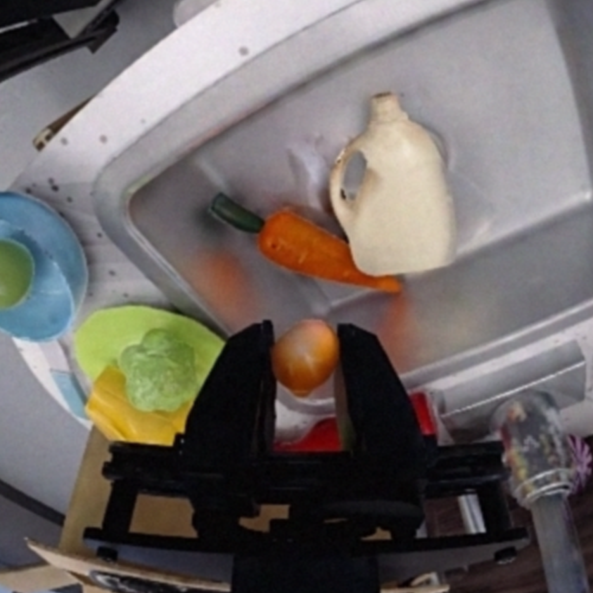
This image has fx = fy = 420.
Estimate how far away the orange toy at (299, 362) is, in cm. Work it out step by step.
Physical size ≈ 2.0 cm
Opposite edges: (280, 382), (333, 328)
Apparent size = √((333 − 280)² + (382 − 328)²) = 76 px
Depth = focal length × physical size ÷ apparent size = 420 × 2.0 ÷ 76 = 11.1 cm
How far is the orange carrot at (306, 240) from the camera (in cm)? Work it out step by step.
Physical size ≈ 2.8 cm
Opposite edges: (292, 271), (315, 224)
Apparent size = √((315 − 292)² + (271 − 224)²) = 52 px
Depth = focal length × physical size ÷ apparent size = 420 × 2.8 ÷ 52 = 22.6 cm
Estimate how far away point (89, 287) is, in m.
0.188
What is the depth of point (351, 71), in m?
0.181
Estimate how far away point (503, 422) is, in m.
0.212
